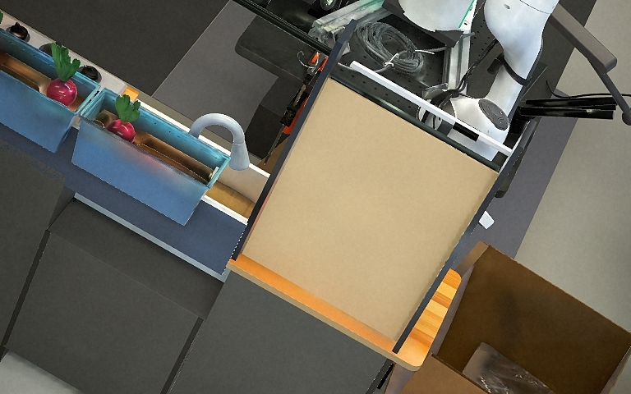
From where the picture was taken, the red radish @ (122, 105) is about 316 cm away.
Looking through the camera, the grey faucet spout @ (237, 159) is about 327 cm away.
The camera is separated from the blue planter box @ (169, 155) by 322 cm.
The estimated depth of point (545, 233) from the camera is 461 cm.
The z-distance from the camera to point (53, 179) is 334 cm.
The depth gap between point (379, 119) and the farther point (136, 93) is 49 cm.
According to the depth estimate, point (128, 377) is 356 cm from the camera.
